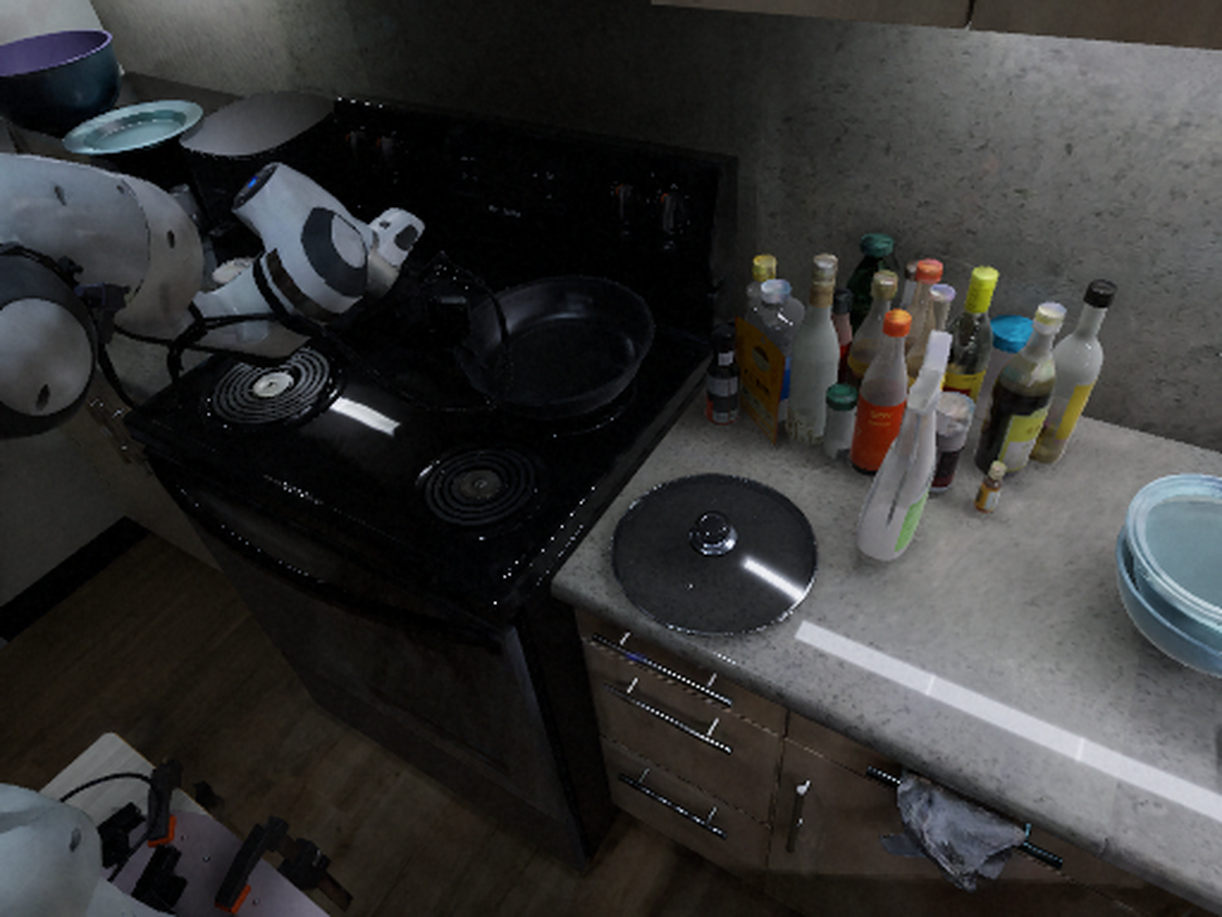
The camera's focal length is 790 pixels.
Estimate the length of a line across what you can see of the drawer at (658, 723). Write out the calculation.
True size ~ 31.4 cm
Opposite edges: (592, 694), (780, 778)
Apparent size = sqrt((780 - 592)**2 + (778 - 694)**2) = 206 px
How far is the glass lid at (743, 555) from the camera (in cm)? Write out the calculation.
True size ~ 26.2 cm
Opposite edges: (611, 555), (818, 555)
Apparent size = 818 - 611 = 207 px
Depth = focal length * true size / apparent size = 790 * 26.2 / 207 = 100.0 cm
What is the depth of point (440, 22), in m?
1.316
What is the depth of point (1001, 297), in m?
1.107
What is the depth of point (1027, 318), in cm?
108.8
